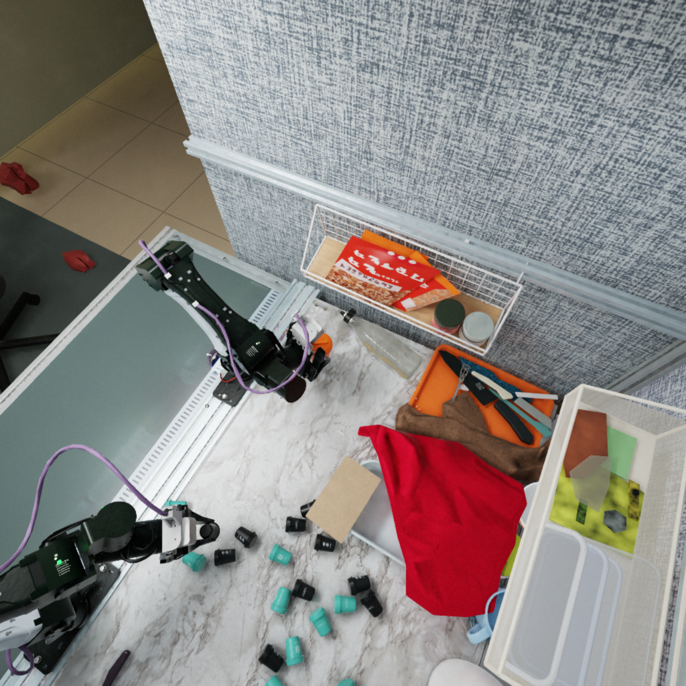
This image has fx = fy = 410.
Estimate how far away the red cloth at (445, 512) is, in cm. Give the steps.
Physical size ≈ 28.6 cm
Opposite edges: (395, 528), (523, 489)
Apparent size = √((523 - 395)² + (528 - 489)²) = 134 px
Distance = focal length · physical size / apparent size = 410 · 28.6 / 134 = 87.5 cm
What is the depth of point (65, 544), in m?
0.644
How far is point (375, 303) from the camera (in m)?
0.896
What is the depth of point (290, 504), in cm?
93.2
